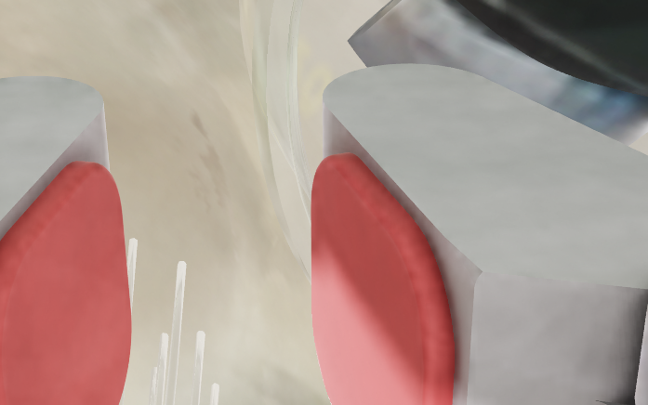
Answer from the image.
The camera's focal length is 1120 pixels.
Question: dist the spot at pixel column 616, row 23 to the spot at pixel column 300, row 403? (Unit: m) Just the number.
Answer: 0.28

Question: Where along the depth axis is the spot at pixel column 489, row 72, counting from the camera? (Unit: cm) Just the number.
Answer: 21

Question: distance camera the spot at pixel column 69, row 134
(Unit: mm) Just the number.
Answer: 111

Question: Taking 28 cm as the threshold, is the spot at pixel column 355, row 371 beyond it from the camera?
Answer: nope

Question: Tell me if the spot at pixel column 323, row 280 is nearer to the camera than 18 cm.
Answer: yep

